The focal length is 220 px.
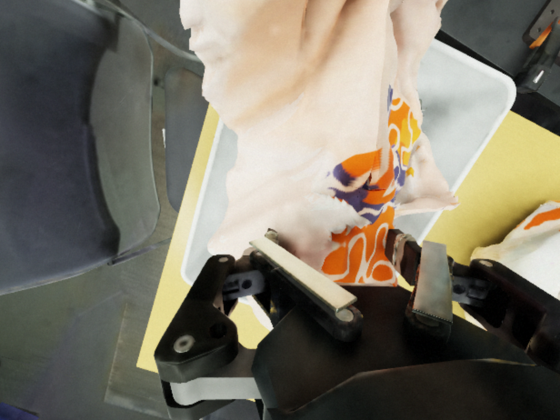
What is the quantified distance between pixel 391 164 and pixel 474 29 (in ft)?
1.478

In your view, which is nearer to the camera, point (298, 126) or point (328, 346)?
point (328, 346)

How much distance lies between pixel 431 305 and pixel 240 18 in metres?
0.129

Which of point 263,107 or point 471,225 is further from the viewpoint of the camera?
point 471,225

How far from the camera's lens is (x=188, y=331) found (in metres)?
0.068

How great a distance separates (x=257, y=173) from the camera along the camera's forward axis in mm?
176

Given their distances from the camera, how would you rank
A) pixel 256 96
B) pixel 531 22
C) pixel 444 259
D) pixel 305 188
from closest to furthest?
pixel 444 259, pixel 305 188, pixel 256 96, pixel 531 22

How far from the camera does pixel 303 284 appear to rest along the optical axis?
3.07 inches

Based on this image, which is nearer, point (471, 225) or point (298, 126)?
point (298, 126)

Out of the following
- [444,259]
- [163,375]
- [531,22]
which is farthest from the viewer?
[531,22]

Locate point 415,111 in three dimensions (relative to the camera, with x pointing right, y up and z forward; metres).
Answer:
(0.105, 0.077, 0.168)

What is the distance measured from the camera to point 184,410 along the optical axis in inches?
2.56

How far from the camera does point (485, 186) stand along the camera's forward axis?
0.414 m

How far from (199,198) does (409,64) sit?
24.5cm

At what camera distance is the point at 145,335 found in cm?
57.2

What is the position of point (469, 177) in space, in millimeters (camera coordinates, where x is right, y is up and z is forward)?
(361, 62, 410)

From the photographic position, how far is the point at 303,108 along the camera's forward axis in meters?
0.130

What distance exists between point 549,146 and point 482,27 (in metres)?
0.243

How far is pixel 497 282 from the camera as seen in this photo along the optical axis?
0.308ft

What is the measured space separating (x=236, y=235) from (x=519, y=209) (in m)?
0.570

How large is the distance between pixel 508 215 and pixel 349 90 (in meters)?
0.539

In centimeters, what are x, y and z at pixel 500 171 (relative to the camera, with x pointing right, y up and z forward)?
(41.5, 7.3, 40.4)

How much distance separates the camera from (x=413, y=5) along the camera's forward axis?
130mm
